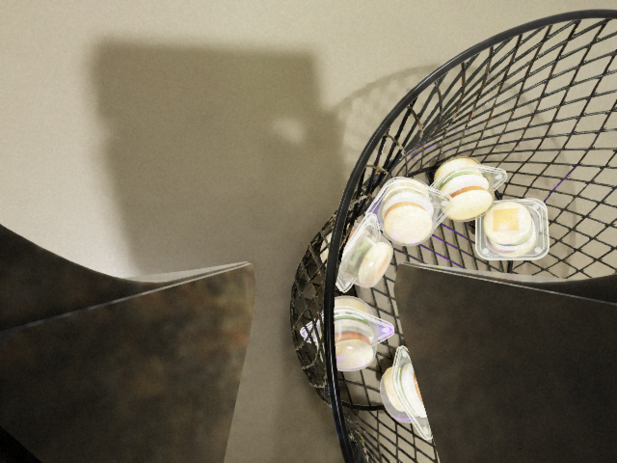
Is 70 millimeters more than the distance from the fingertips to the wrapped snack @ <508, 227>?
no
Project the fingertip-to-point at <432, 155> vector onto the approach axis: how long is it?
124 millimeters
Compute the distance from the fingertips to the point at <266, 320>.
91 millimeters
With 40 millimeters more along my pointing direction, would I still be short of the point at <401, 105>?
no
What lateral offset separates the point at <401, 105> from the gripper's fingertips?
20 millimeters right
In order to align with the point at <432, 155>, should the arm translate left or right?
right
